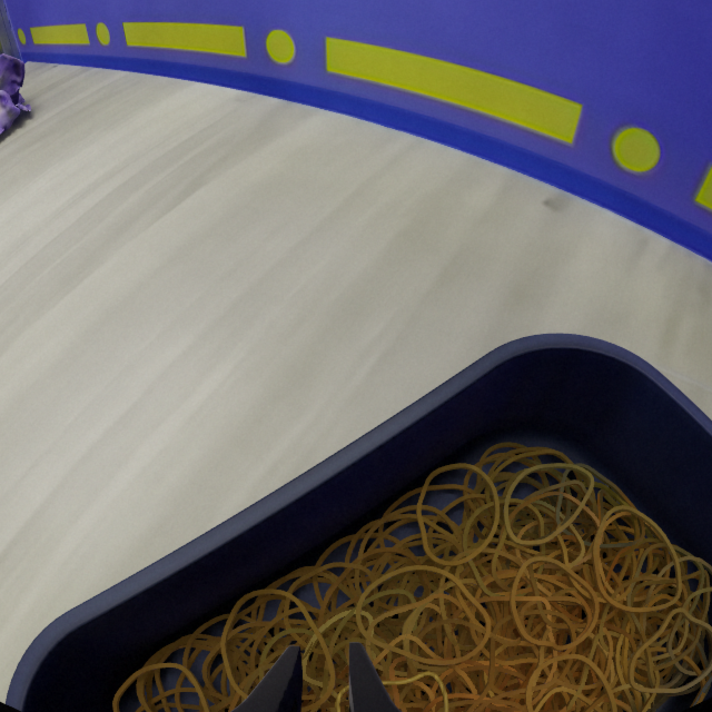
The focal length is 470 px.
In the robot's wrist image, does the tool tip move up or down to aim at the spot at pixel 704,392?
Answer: Up.
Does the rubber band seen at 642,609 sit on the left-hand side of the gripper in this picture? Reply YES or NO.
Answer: NO.
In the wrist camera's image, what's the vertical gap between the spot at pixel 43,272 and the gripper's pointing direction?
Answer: 10.5 centimetres up.
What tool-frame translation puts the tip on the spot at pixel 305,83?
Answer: 3.6 centimetres left, 27.8 centimetres up and 33.3 centimetres forward.
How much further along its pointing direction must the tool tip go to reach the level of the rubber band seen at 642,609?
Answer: 2.3 centimetres.
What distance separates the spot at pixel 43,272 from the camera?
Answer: 27.9 centimetres.
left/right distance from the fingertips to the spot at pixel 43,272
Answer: 20.6 centimetres left.
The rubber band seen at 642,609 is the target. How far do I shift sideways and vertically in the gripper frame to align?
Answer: 11.5 centimetres right and 1.8 centimetres down.
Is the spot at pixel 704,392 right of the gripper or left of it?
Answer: Right.
